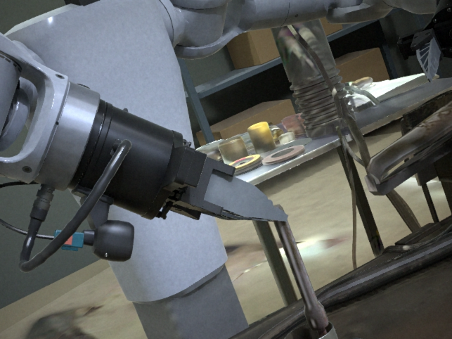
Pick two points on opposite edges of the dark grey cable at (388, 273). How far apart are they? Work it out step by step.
Actual size: about 2.7 cm
Edges: (383, 262), (392, 282)
Size in the image = sqrt((392 - 383)^2 + (282 - 262)^2) = 22 px
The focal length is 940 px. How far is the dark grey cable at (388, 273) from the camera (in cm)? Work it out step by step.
Depth = focal length * actual size / size in the image = 940 * 2.7 / 22 = 115.4 cm
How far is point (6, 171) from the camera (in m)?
0.653
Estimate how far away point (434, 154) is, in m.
1.254
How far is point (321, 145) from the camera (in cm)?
241.9
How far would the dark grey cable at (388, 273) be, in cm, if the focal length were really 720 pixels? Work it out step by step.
Depth = focal length * actual size / size in the image = 720 * 2.7 / 22 = 88.4 cm
